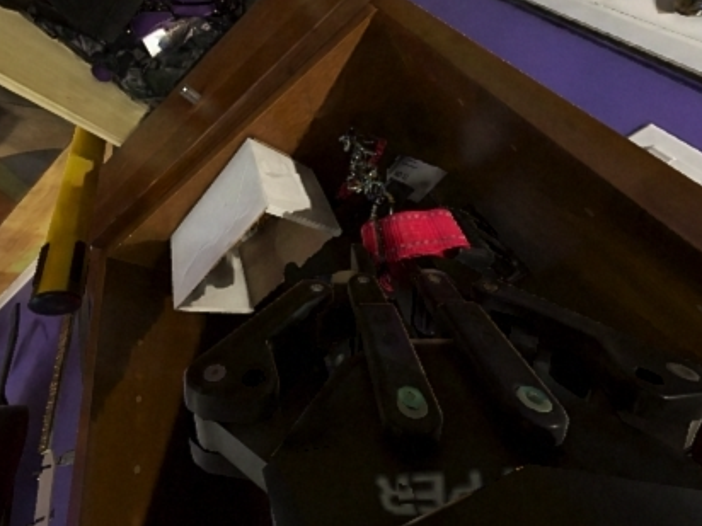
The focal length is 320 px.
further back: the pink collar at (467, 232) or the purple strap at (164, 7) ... the purple strap
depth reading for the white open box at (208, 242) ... 25.4 centimeters
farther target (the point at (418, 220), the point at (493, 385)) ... the point at (418, 220)
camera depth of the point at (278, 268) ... 31.8 centimeters
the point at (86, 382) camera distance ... 25.0 centimeters
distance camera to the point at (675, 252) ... 12.1 centimeters
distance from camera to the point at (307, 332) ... 12.2 centimeters
